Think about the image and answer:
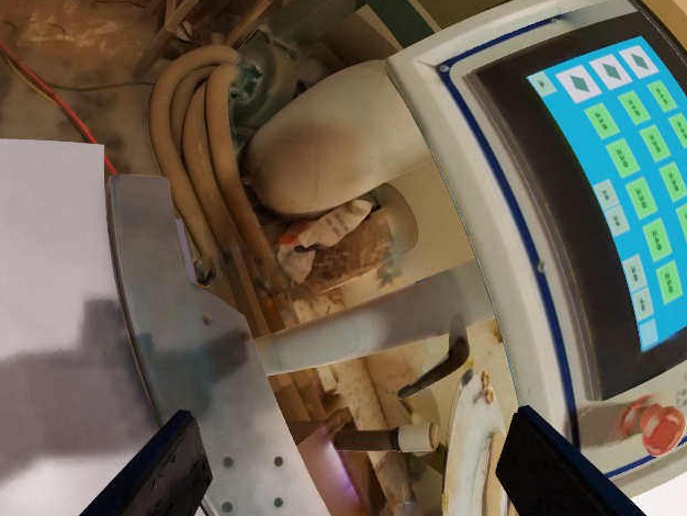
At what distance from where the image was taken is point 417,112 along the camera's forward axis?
222 millimetres

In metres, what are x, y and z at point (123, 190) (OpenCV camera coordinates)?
(-0.185, -0.057, 0.205)

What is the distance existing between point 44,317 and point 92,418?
3.04 inches

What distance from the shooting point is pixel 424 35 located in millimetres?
1087

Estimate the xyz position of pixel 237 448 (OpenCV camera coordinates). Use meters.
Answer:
(-0.087, 0.156, 0.205)

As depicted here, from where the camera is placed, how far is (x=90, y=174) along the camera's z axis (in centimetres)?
19.2

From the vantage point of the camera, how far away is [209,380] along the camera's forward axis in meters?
0.214

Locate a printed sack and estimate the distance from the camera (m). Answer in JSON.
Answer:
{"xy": [289, 246], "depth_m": 1.603}

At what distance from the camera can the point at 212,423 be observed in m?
0.199

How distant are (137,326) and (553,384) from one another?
0.993 feet

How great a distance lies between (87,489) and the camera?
4.24 inches

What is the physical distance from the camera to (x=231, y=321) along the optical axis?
0.254 meters

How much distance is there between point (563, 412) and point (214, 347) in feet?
0.917

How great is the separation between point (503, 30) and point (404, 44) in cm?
124.1

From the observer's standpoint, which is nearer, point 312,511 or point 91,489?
point 91,489

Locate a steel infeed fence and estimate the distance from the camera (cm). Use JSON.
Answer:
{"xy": [231, 387], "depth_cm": 22.7}

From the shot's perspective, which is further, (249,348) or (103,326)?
(249,348)

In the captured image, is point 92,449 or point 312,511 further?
point 312,511

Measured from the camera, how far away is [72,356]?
0.471 feet
